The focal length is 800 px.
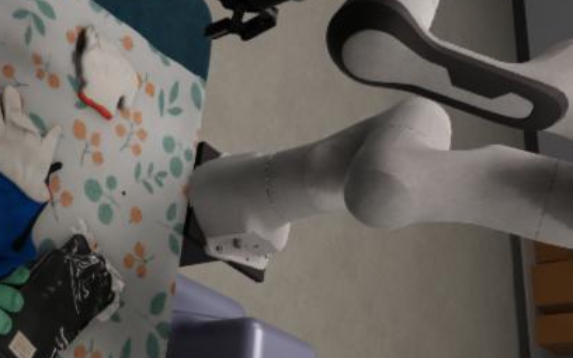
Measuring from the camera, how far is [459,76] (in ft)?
2.802

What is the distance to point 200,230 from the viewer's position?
127.3 cm

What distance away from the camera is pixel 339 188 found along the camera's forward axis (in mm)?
1190

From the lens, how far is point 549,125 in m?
0.886

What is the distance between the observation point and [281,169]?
47.32 inches

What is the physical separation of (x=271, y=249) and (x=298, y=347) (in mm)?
189

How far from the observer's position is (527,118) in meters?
0.879

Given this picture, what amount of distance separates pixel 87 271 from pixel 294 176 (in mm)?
331

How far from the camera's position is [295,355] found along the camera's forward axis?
139.3 cm

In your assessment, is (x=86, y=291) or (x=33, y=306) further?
(x=86, y=291)

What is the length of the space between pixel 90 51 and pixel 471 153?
0.545 meters

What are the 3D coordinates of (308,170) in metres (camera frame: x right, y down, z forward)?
(0.031, -0.012, 1.176)

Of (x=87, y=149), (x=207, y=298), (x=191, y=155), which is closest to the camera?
(x=87, y=149)

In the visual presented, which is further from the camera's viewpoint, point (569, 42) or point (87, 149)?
point (87, 149)

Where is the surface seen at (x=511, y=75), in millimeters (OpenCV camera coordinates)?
(230, -108, 855)

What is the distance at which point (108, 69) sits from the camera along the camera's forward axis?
1.159m

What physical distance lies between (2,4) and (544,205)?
74.9 cm
